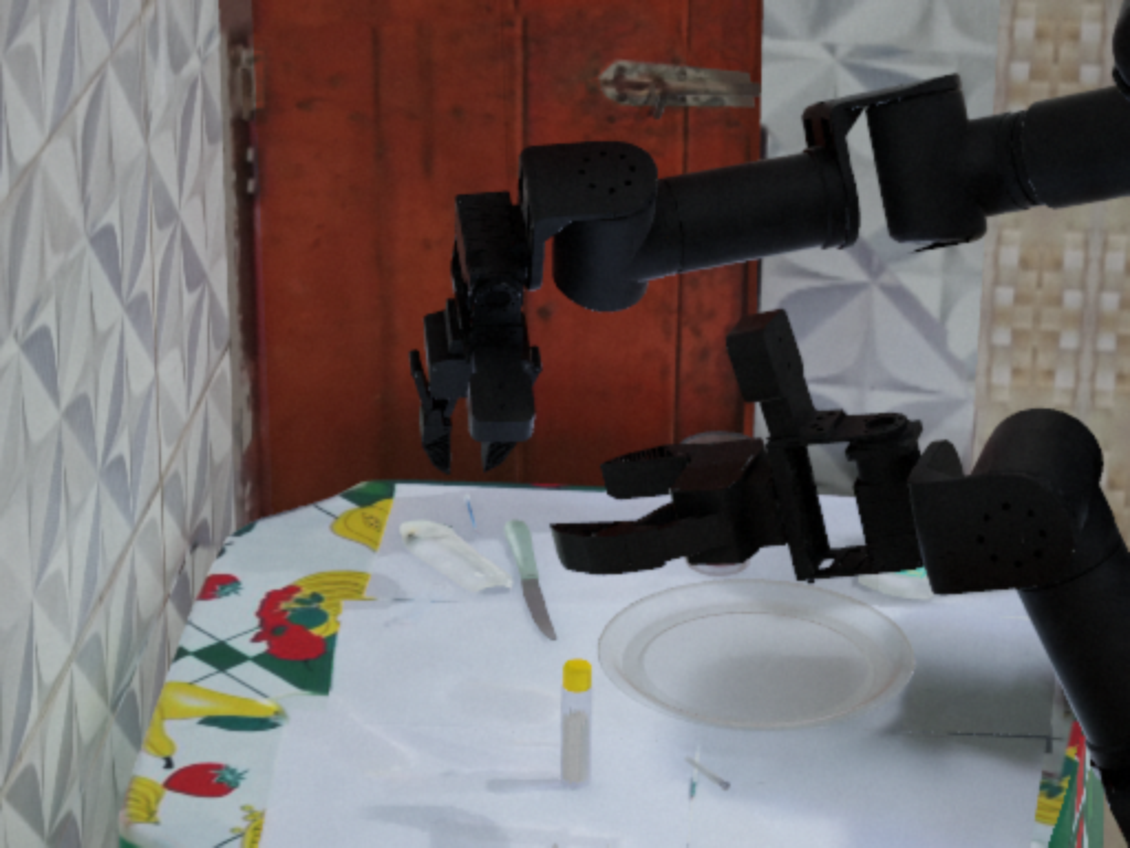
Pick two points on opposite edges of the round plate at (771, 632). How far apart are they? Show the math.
Real span ≈ 23.7 cm
Edges: (598, 654), (913, 654)
Span in the image = 913 - 598 = 315 px
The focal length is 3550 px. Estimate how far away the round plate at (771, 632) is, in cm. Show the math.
Distance from the camera = focal length * real span / span in the image = 3550 * 23.7 / 315 = 267.1 cm
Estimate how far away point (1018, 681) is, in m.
2.671
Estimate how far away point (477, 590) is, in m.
2.791
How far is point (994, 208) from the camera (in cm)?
273.7
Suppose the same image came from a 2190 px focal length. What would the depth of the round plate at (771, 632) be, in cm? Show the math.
Distance from the camera = focal length * real span / span in the image = 2190 * 23.7 / 315 = 164.8 cm
